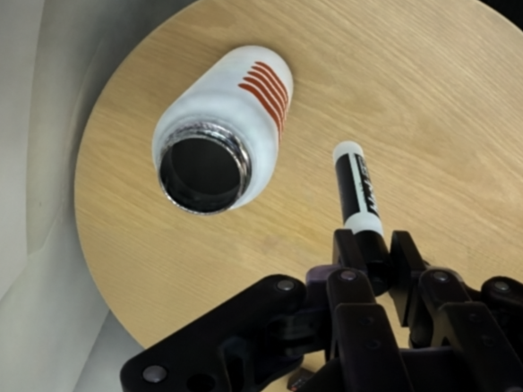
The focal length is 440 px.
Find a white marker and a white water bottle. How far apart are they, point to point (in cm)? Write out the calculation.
White marker: pixel (350, 153), depth ≈ 24.2 cm
White water bottle: pixel (208, 166), depth ≈ 37.0 cm
Gap in the image plane ≈ 10.8 cm
Depth gap = 37.0 − 24.2 = 12.8 cm
Straight-line distance = √(gap in the image plane² + depth gap²) = √(10.8² + 12.8²) = 16.7 cm
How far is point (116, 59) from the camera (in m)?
0.618
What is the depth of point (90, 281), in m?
0.874
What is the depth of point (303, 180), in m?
0.527
